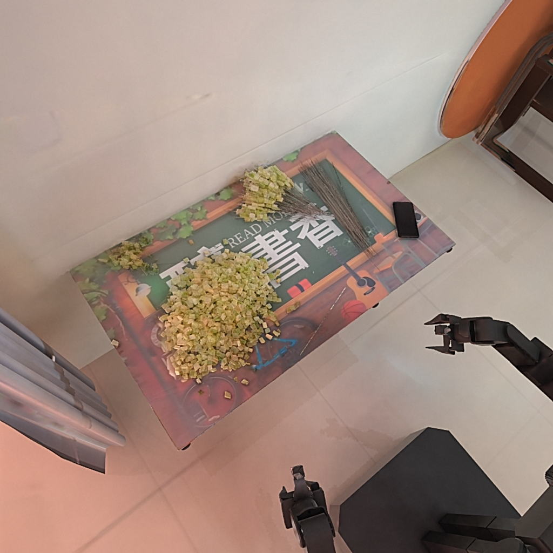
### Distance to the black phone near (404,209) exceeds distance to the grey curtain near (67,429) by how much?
approx. 0.23 meters

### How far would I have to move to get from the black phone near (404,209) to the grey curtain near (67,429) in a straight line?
approx. 1.43 meters

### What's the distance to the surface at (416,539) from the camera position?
approx. 1.55 meters

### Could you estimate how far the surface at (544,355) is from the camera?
approx. 1.19 meters

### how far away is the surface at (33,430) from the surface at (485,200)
approx. 2.66 meters

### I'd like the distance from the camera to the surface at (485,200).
approx. 2.67 meters

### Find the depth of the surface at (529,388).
approx. 2.12 meters

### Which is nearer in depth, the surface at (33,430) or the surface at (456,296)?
the surface at (33,430)

